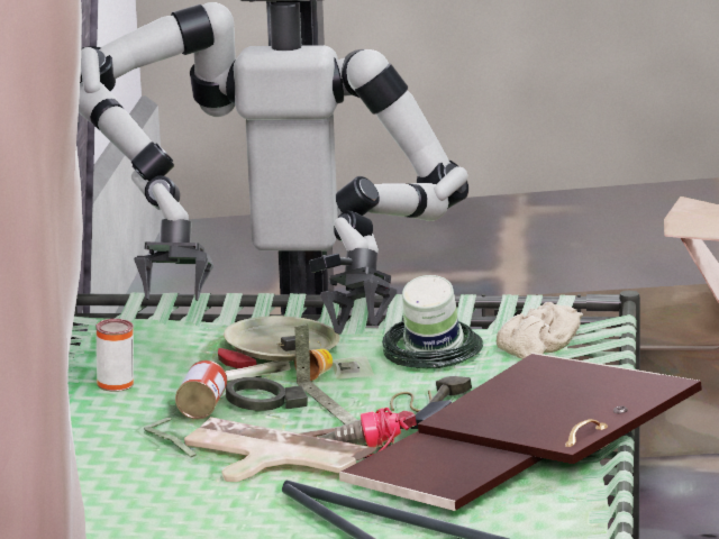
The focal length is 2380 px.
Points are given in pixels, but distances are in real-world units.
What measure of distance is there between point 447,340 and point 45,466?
2031 mm

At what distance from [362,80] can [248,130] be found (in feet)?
0.97

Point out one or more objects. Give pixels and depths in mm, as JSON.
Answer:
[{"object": "dark grey pipe", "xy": [288, 492], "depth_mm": 3929}, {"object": "brown panel", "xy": [412, 478], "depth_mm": 3931}, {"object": "dark grey ring clamp", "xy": [287, 395], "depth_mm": 4318}, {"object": "wide scraper", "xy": [312, 451], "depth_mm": 4074}, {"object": "cabinet door", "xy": [515, 405], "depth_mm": 4122}]

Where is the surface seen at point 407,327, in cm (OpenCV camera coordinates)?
(9.0, 10.9, 447.0)

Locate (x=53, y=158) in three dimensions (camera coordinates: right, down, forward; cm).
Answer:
(-31.2, -11.3, 242.6)

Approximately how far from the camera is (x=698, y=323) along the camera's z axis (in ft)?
17.28

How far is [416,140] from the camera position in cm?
458.3

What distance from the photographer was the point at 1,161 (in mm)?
2365

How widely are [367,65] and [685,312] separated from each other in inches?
46.00

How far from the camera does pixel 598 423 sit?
3957 mm

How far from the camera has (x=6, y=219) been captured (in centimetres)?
238.4

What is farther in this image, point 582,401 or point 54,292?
point 582,401

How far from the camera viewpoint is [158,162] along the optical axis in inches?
172.93

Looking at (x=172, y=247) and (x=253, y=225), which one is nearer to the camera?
(x=172, y=247)

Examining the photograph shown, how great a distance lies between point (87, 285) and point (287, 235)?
1.16 metres

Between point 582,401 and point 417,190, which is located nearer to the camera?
point 582,401

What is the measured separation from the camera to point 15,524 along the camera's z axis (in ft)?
8.18

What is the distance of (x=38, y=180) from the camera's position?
2406 millimetres
